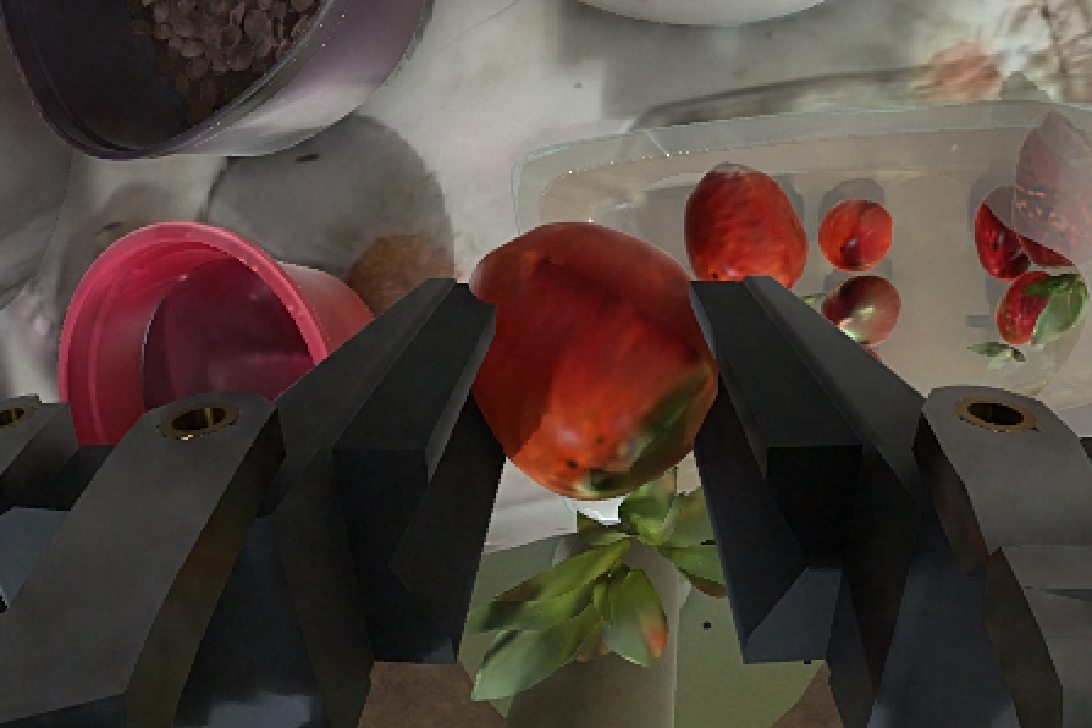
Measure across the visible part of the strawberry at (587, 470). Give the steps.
True size: about 6.1 cm
Edge pixels: (577, 222), (596, 656)
Size in the image = sqrt((596 - 577)^2 + (656 - 222)^2) = 434 px
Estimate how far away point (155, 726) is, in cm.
2.4
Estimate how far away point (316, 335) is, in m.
0.169
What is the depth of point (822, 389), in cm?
6.5
